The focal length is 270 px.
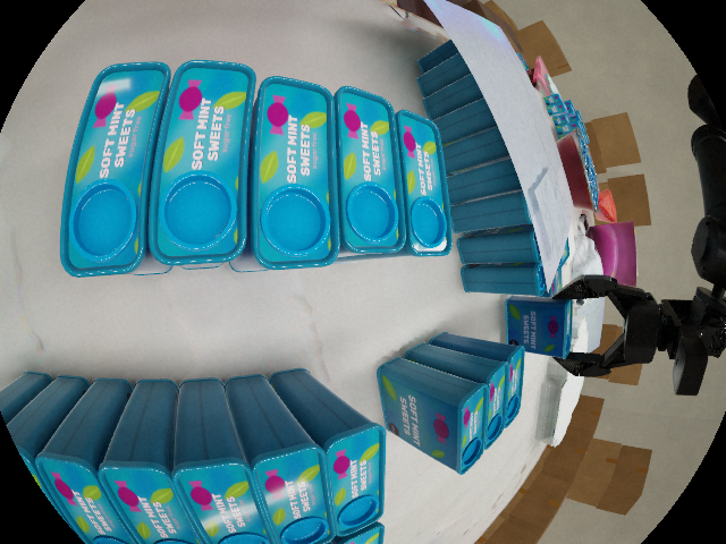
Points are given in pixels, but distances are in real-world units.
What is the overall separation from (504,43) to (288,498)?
53.1 centimetres

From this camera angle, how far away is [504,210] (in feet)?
0.79

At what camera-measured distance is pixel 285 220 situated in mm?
100

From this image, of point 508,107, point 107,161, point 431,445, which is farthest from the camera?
point 508,107

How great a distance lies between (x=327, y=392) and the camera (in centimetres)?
15.7

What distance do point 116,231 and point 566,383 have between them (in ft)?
2.55

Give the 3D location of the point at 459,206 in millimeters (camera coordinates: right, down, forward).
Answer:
(111, -74, 286)

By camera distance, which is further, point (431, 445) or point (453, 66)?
point (453, 66)

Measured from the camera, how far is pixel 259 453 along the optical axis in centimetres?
9.0

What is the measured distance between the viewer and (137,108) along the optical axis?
6.1cm

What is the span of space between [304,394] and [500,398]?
16.8cm

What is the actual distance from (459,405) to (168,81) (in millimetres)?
238

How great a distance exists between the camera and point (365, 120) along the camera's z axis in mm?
118

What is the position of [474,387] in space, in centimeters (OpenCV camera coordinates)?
(8.3, 8.5, 17.4)

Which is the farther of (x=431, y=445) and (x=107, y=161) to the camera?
(x=431, y=445)

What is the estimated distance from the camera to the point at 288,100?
0.10 meters

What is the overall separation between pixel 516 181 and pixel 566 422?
78.2 centimetres

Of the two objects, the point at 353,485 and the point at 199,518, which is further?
the point at 353,485

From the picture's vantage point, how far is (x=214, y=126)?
0.261ft

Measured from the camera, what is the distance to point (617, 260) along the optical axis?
0.70 meters

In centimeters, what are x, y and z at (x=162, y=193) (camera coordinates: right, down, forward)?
(-6.8, -2.7, 7.1)

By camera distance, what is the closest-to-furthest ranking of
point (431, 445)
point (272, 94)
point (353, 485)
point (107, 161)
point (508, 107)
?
point (107, 161) < point (272, 94) < point (353, 485) < point (431, 445) < point (508, 107)

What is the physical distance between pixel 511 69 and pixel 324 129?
12.76 inches
